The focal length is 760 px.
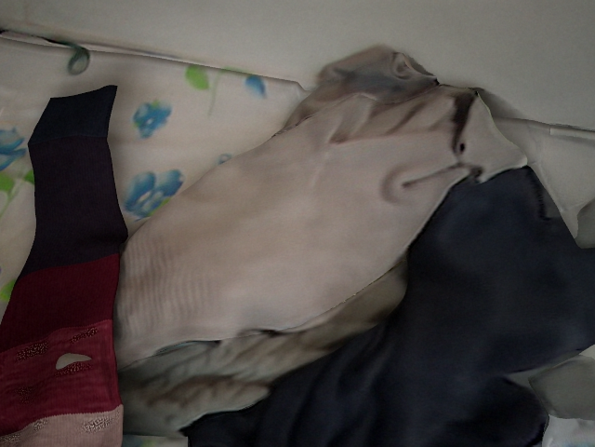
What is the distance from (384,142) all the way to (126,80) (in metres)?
0.372

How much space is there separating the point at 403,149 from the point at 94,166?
40.3 cm

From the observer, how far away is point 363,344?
2.748 feet

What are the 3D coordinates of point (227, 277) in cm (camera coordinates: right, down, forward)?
(-7.7, 5.9, 83.1)

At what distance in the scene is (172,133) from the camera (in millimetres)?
1034

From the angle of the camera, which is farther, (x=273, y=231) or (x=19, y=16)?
(x=19, y=16)

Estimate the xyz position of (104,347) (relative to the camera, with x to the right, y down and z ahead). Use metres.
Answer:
(-0.204, 0.132, 0.798)

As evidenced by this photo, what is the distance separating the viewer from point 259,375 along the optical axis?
82.2 centimetres

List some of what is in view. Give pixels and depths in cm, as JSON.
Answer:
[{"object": "beige grey sweater", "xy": [232, 255], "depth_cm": 85.0}]

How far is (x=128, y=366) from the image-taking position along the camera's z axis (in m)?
0.815

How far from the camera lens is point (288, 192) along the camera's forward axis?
3.119 feet

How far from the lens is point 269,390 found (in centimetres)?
81.5

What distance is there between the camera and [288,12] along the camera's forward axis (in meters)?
1.001

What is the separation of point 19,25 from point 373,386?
694mm

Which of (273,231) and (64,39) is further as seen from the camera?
(64,39)

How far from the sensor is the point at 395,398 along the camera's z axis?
79.5cm

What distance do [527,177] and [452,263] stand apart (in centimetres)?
21.8

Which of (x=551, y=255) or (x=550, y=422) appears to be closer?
(x=550, y=422)
